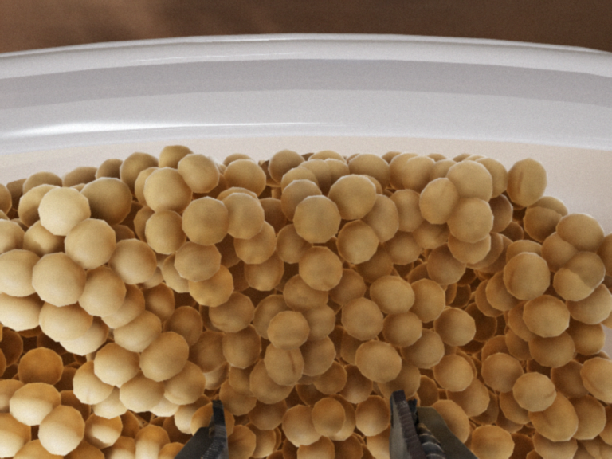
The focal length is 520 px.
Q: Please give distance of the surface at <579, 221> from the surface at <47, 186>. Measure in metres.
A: 0.081
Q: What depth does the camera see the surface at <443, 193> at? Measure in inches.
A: 3.1
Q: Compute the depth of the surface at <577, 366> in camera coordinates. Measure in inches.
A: 3.4
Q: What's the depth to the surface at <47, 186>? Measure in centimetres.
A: 7.8
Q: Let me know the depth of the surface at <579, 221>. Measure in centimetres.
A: 8.0
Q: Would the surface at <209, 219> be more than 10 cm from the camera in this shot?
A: No.
